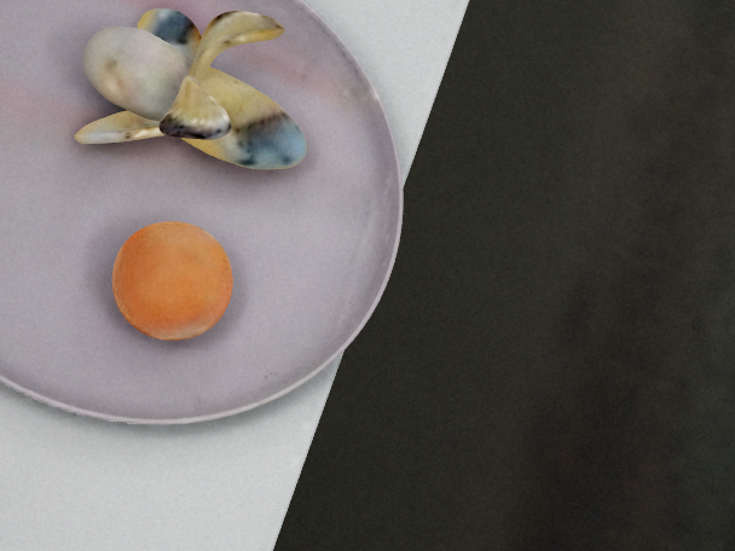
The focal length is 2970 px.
Quick one: depth of the small orange ball at 165,271? Give it in feet. Roughly is fine. Write numbers in words.
Five feet

How far into the scene is the banana at 237,117, counting from the camera? Give it in feet. Roughly is fine. Write numbers in words.
Five feet

Depth reading at the spot at 110,51? Give it in feet. Roughly is fine. Write numbers in words.
Five feet

